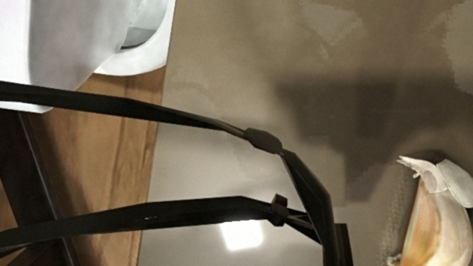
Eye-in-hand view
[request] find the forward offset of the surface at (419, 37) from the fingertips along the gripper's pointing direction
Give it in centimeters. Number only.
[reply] 2.6
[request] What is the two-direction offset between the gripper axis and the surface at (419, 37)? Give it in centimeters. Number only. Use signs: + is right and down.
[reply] -0.3, -5.7
